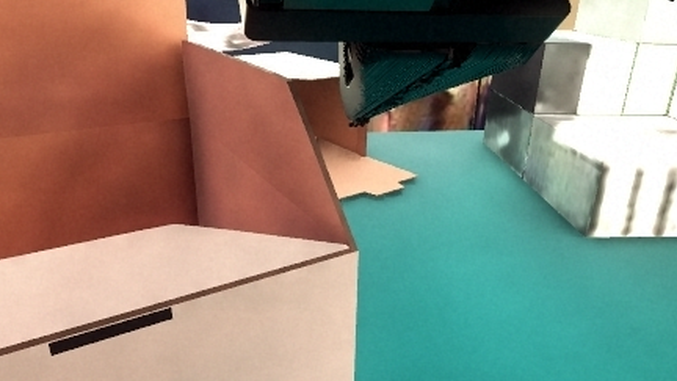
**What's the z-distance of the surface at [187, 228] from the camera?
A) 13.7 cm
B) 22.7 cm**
A

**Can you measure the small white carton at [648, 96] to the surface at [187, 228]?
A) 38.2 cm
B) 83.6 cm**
B

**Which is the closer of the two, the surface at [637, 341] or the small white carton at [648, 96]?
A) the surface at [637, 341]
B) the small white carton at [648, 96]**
A

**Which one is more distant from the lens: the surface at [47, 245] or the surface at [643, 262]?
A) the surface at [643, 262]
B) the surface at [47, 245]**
A

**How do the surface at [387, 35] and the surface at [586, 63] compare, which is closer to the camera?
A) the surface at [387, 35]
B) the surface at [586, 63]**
A

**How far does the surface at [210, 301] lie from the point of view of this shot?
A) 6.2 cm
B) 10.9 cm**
B

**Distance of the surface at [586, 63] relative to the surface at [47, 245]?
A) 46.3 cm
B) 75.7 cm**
B

